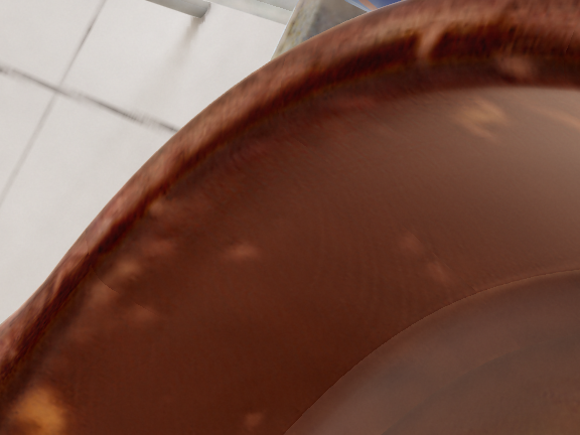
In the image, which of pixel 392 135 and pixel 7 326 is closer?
pixel 392 135

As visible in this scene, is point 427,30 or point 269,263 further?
point 269,263

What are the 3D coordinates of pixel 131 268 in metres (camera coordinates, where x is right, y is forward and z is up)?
(-0.026, 0.393, -0.008)

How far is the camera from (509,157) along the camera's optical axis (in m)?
0.351

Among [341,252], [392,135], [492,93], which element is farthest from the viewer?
[341,252]

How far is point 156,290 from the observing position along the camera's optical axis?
1.298 feet

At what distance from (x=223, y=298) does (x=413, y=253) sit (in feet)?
0.113

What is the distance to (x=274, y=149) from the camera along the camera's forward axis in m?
0.372

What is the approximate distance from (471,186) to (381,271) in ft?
0.101

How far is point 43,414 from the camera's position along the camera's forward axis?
40.5 centimetres

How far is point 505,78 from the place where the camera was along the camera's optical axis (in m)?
0.328

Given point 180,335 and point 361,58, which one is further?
point 180,335

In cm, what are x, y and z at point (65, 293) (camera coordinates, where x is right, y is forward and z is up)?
(-3.7, 39.9, -1.3)

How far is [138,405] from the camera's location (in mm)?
407

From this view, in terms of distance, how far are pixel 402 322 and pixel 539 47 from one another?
85 millimetres

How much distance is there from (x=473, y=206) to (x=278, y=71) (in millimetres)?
36

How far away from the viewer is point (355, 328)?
1.306 feet

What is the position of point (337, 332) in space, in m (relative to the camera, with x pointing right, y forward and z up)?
(0.008, 0.399, -0.019)

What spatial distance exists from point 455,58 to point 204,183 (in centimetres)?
6.0

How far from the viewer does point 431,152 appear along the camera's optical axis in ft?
1.182

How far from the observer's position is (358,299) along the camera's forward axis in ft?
1.291

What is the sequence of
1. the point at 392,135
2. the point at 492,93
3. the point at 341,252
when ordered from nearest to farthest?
1. the point at 492,93
2. the point at 392,135
3. the point at 341,252

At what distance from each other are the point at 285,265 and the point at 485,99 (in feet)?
0.215
